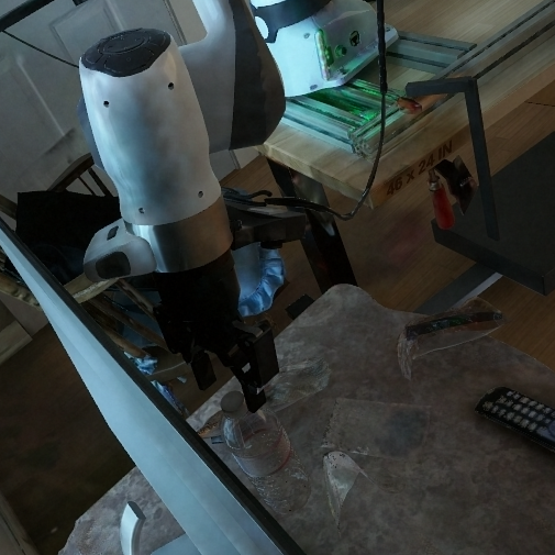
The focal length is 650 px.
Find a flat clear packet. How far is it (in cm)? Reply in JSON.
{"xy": [389, 431], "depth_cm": 81.4}
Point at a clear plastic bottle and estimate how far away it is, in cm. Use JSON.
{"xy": [284, 478], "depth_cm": 74.1}
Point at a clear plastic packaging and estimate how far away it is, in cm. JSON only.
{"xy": [339, 486], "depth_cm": 71.8}
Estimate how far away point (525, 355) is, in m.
0.832
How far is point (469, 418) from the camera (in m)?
0.799
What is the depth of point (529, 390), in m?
0.796
